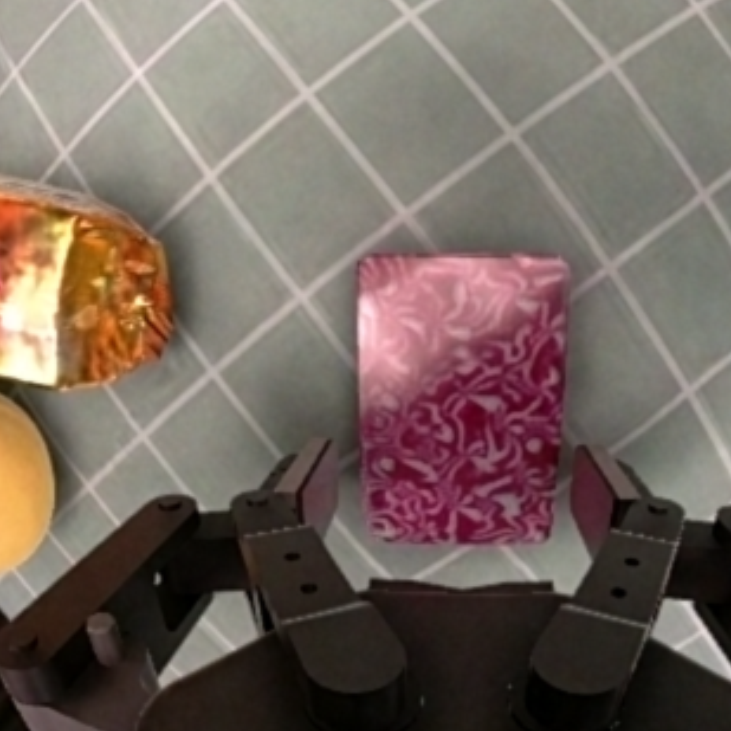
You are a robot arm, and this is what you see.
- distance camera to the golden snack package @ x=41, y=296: 0.121 meters
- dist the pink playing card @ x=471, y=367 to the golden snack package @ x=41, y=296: 0.117 meters
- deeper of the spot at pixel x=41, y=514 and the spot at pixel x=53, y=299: the spot at pixel x=41, y=514
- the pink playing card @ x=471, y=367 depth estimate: 0.144 meters
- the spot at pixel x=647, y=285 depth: 0.138 meters
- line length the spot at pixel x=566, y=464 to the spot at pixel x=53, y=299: 0.153 meters
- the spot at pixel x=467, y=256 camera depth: 0.139 meters
